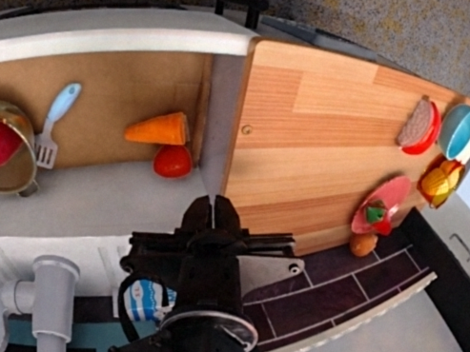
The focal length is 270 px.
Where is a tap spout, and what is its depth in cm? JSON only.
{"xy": [51, 350], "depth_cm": 14.1}
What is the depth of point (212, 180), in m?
0.25
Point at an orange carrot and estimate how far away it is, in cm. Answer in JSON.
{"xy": [173, 124], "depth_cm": 23.7}
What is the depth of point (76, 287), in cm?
24.1
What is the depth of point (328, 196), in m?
0.25
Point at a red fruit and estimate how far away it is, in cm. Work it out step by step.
Pixel: (176, 157)
Edges: (153, 161), (191, 161)
Apparent size = 191 - 153 = 38 px
Real size ≈ 3.8 cm
Distance from the camera = focal length × real size / apparent size = 270 × 3.8 / 38 = 27.0 cm
